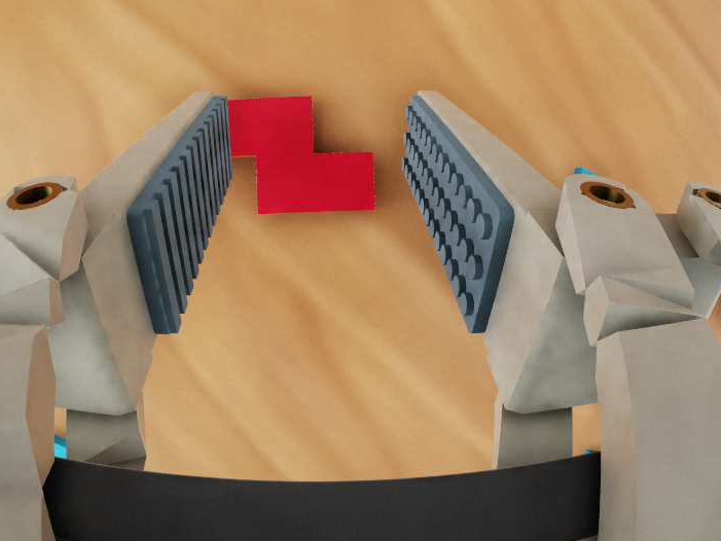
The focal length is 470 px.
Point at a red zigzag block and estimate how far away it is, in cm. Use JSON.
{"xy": [287, 180], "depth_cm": 11.7}
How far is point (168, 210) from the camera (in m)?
0.06
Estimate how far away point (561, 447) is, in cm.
4.4
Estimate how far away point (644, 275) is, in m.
0.03
